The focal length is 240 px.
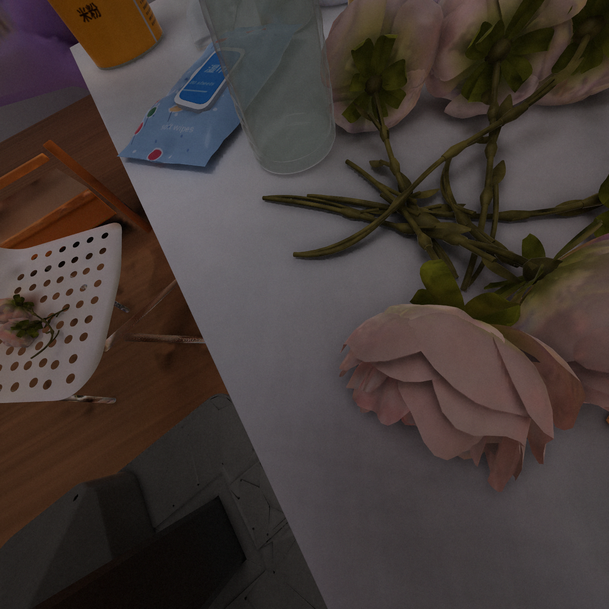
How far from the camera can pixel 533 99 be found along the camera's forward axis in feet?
0.47

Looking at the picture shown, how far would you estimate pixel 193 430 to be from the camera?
1.910ft

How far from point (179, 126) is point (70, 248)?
0.69 meters

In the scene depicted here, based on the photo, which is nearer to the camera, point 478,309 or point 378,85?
point 478,309

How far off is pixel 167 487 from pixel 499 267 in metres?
0.72

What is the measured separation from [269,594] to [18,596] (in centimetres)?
37.9

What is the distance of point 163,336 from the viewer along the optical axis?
64.9 cm

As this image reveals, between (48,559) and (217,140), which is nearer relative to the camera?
(217,140)

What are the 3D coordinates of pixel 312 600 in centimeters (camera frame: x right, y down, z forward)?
(1.5, 51.8, 42.6)

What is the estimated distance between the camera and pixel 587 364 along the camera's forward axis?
70mm

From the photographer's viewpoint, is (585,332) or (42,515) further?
(42,515)

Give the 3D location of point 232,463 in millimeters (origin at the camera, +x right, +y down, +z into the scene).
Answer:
(-159, 352, 539)

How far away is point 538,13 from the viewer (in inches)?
5.46

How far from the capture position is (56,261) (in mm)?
672

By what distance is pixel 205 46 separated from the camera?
0.35 m

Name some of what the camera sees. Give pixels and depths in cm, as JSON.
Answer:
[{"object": "pink flower", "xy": [584, 69], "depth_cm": 15.4}, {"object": "white perforated chair", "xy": [105, 304], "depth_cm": 58.2}, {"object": "translucent vase", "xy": [295, 130], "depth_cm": 17.1}]

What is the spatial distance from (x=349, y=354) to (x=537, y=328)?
6.4 centimetres

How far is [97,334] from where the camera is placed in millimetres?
551
